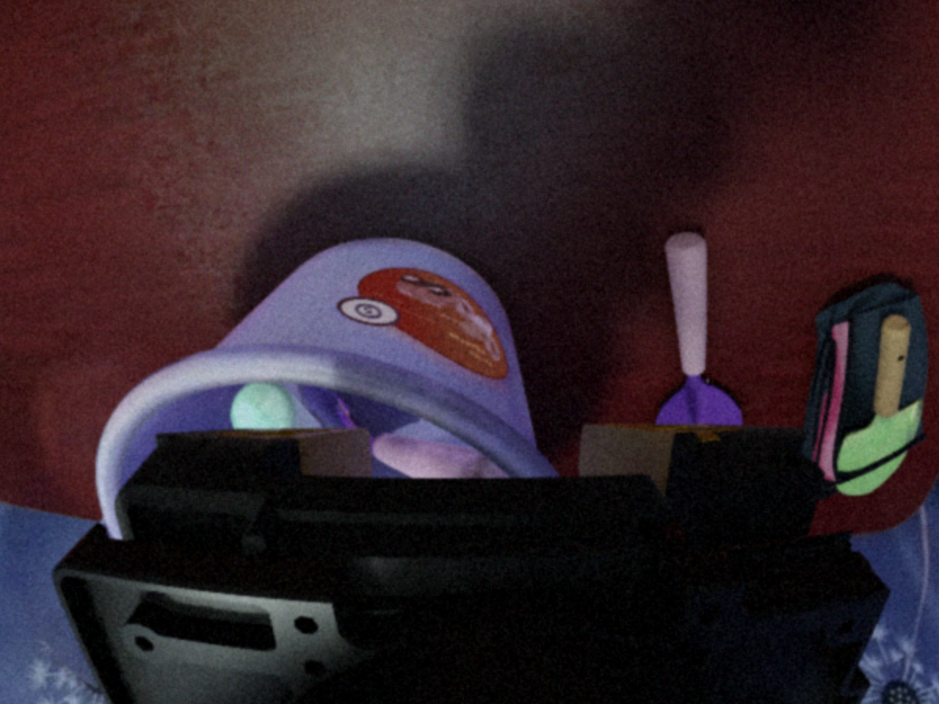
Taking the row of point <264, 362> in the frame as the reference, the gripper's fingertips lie below it.
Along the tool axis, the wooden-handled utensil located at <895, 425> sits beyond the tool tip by 17.3 centimeters.
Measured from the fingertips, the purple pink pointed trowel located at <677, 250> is 20.4 centimeters away.
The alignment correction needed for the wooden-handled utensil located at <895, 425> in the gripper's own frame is 31.3 centimeters to the right and 7.7 centimeters down.
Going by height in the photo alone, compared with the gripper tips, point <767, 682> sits lower.
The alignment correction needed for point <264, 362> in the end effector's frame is 6.5 centimeters to the left and 1.7 centimeters up.
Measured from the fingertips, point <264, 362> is 7.2 centimeters away.
